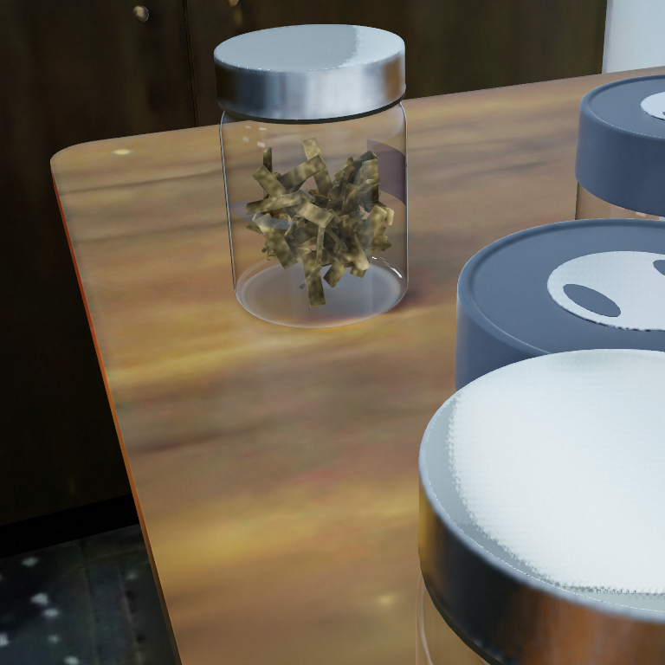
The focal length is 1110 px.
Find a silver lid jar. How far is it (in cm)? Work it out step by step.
Position in the image: (295, 209)
Opposite edges: (312, 124), (322, 328)
Size in pixels = sqrt((322 - 312)^2 + (328 - 124)^2) = 204 px
Real size ≈ 9.1 cm
Distance = focal length * real size / size in pixels = 1110 * 9.1 / 204 = 49.5 cm
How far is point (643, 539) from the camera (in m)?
0.17
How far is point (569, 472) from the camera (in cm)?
19.0
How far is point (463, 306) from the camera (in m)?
0.27
